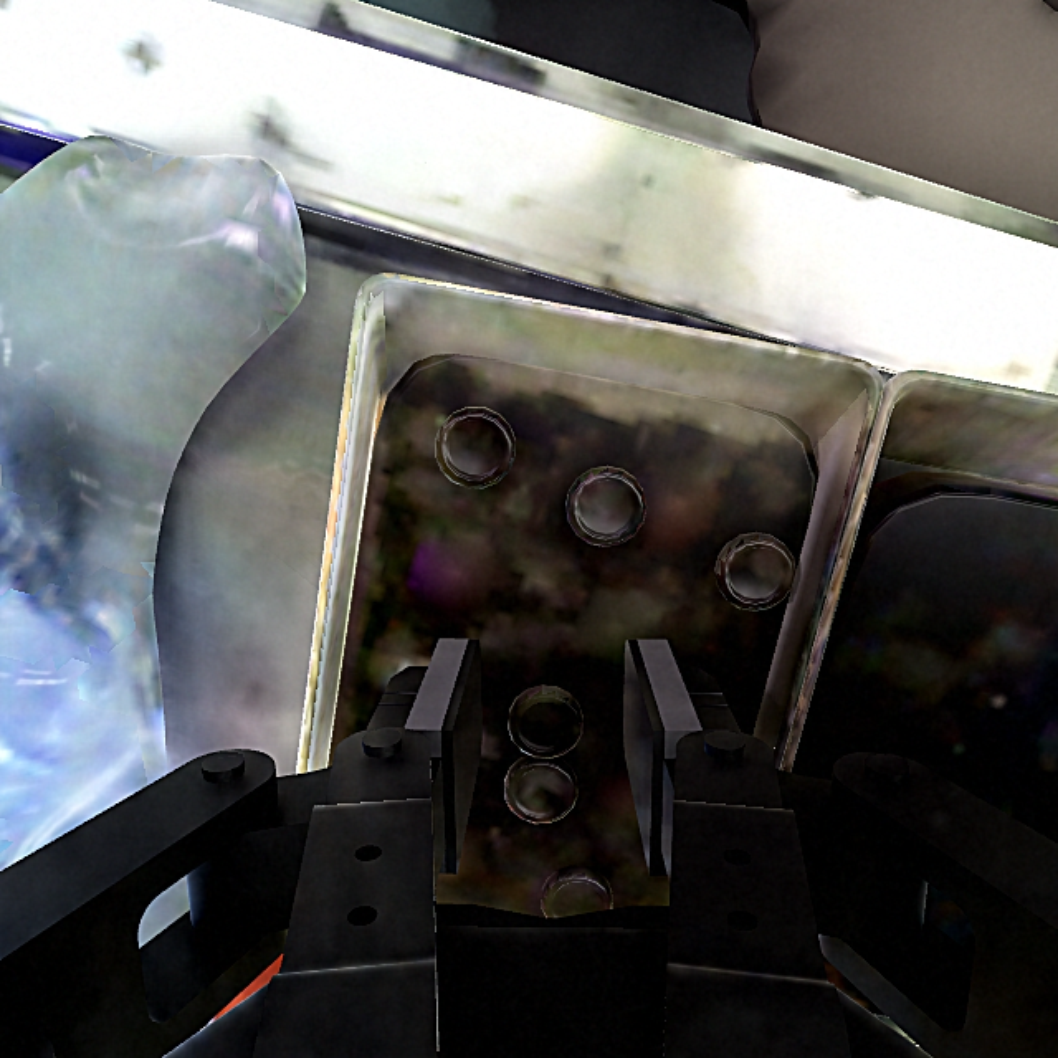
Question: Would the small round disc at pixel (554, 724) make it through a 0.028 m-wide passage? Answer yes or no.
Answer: yes

